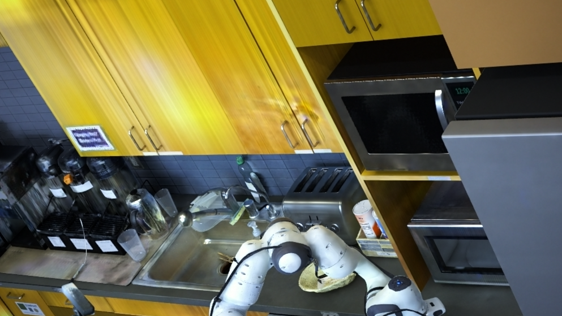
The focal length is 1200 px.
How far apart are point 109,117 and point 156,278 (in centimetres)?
72.7

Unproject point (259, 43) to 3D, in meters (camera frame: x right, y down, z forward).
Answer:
(-0.070, -0.372, 3.904)

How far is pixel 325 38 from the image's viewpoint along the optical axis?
345.7cm

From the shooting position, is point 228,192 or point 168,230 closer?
point 228,192

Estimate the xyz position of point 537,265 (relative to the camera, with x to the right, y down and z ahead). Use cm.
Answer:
(68.0, 28.7, 318.4)

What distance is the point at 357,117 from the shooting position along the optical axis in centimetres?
361.1

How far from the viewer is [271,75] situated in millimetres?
3972

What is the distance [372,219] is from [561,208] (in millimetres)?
1310

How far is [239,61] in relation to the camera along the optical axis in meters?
4.008

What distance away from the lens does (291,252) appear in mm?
3518

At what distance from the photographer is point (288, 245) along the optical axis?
3.528m

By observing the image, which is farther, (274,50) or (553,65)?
(274,50)

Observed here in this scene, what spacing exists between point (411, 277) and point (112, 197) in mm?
1577

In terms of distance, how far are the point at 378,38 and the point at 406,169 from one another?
1.607 feet

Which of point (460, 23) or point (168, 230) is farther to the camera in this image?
point (168, 230)

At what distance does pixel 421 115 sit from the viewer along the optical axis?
11.363 feet

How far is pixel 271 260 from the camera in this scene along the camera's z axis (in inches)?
142.55
